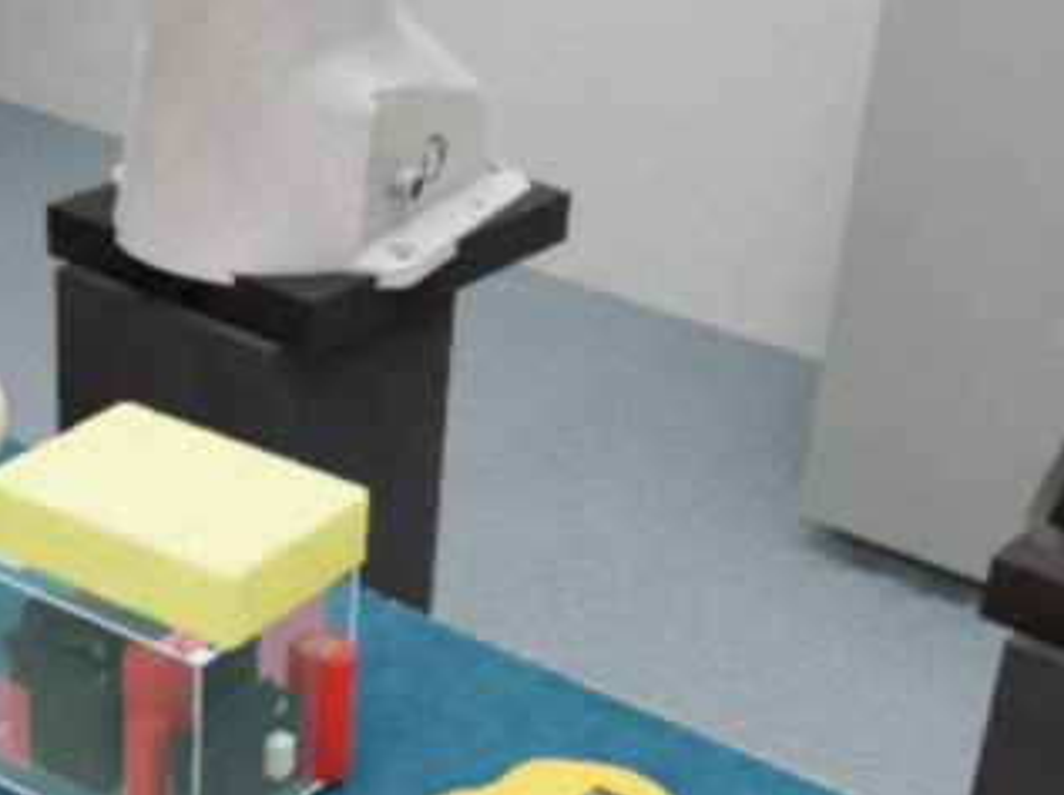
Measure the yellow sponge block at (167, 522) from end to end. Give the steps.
Actual span ≈ 10.7 cm
Edge pixels: (4, 463), (331, 581)
Span in pixels = √((331 − 4)² + (581 − 463)²) = 348 px
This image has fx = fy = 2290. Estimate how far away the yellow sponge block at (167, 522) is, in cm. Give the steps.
Distance from the camera = focal length × actual span ÷ span in pixels = 2290 × 10.7 ÷ 348 = 70.4 cm
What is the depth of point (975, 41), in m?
2.057
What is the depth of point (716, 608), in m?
2.284
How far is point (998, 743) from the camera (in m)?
0.865
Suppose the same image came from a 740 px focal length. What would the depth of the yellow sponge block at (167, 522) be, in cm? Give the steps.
Distance from the camera = focal length × actual span ÷ span in pixels = 740 × 10.7 ÷ 348 = 22.8 cm
